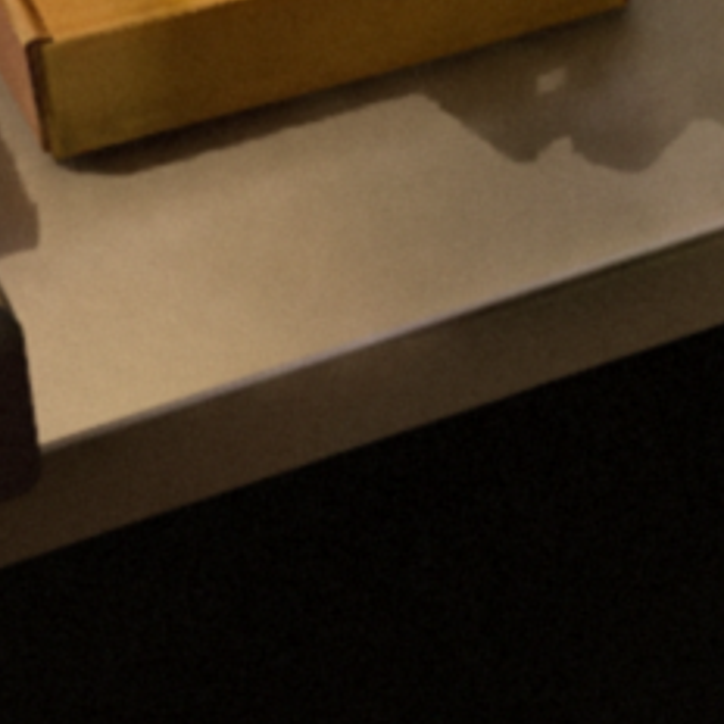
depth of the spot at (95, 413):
1.19 m
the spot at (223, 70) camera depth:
1.25 m
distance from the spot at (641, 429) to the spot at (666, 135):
0.64 m
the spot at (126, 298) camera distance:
1.22 m
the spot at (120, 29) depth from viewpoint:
1.23 m
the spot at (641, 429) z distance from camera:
1.89 m
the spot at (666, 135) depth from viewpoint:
1.25 m
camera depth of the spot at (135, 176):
1.25 m
